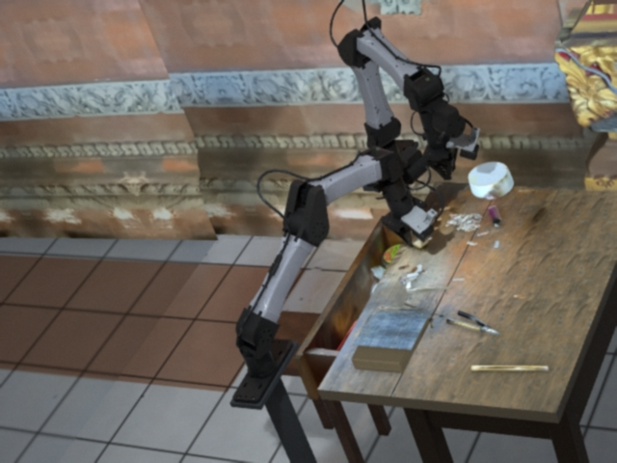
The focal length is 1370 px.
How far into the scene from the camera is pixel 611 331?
10.367ft

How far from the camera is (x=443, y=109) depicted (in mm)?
3241

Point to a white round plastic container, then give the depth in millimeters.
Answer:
[500,181], 3388 millimeters

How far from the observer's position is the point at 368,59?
3.45 m

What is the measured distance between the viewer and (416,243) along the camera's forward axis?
3.31 meters

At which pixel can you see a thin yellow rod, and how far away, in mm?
[529, 367], 2877 mm

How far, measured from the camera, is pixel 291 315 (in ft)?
12.62

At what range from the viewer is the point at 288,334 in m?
3.78

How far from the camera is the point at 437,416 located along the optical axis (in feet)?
10.10

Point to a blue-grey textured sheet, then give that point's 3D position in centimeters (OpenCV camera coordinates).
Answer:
(381, 332), at (16.3, 22.6, 306.8)

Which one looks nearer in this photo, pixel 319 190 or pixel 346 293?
pixel 319 190

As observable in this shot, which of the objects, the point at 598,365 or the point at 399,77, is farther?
the point at 399,77

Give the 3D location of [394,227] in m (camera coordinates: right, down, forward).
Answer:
(0.205, -0.010, 3.253)

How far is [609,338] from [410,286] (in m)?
0.47

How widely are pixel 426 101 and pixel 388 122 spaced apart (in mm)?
293

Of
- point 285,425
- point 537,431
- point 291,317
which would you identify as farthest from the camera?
point 291,317

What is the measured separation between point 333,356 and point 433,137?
1.931ft

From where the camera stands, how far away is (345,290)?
11.164 ft

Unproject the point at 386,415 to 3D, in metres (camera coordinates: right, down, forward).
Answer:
(0.225, 0.532, 3.969)

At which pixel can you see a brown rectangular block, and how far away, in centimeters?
(394, 363), 298.2 centimeters

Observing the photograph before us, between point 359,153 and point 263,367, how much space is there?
1.764ft
